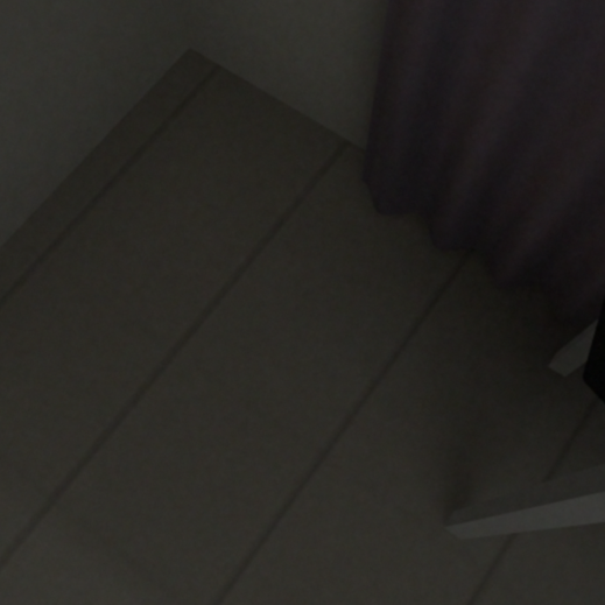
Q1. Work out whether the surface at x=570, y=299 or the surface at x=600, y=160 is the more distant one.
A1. the surface at x=570, y=299

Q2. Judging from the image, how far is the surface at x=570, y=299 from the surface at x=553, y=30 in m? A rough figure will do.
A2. roughly 0.54 m

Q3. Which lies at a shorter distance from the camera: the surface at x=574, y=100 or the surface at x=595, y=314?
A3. the surface at x=574, y=100

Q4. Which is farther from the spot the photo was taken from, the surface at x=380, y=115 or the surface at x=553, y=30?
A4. the surface at x=380, y=115

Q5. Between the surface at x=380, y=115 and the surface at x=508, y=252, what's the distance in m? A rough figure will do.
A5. roughly 0.37 m

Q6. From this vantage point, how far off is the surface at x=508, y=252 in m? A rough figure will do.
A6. roughly 1.20 m

